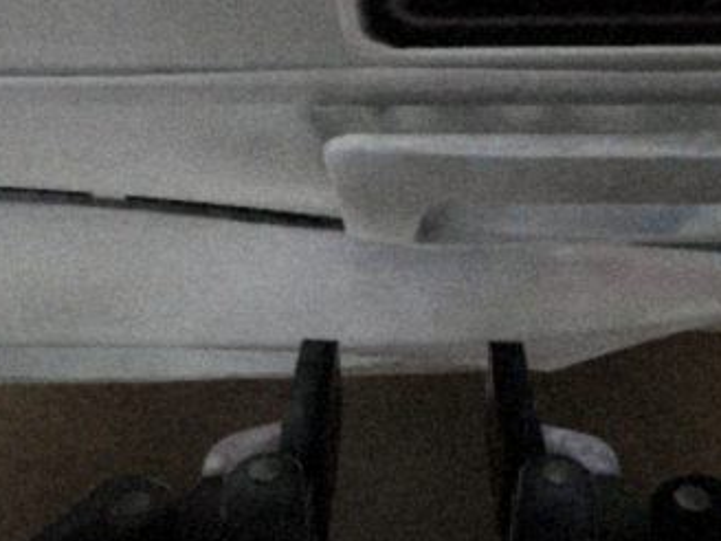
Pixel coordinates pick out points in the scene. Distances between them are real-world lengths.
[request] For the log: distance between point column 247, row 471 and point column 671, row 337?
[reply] About 36.6 inches.
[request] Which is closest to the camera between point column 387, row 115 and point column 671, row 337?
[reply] Point column 387, row 115.
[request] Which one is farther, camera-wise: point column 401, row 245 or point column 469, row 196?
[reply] Point column 401, row 245.
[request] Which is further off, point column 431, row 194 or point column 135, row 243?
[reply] Point column 135, row 243.
